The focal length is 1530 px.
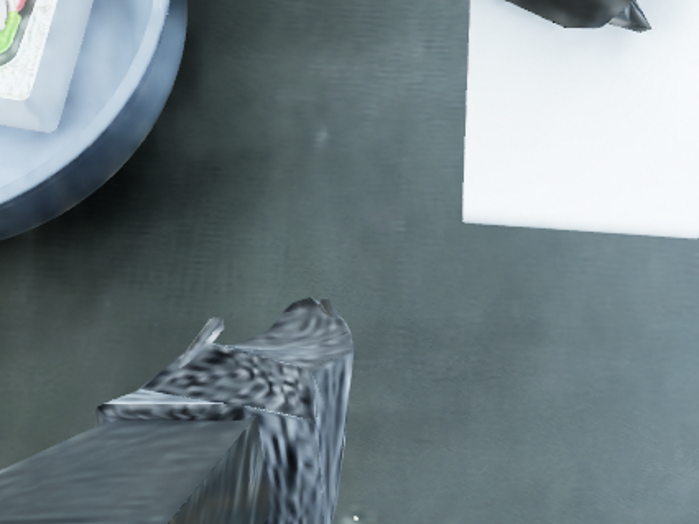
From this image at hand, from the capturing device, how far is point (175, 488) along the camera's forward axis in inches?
4.00

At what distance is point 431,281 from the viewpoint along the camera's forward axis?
37.8cm

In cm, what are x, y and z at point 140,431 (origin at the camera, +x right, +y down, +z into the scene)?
(-1.5, 1.2, 11.5)

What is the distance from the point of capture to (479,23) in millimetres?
133

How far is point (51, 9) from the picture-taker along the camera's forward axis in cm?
38.1

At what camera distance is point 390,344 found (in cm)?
37.5

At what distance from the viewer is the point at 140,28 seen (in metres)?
0.399

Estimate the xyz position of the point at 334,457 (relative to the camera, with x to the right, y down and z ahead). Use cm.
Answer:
(-0.1, 1.7, 13.6)

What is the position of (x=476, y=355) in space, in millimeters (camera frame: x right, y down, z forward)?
(31, 23, 371)

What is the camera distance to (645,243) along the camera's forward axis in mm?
374

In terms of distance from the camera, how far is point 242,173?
1.282 ft

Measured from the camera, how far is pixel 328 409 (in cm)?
13.2
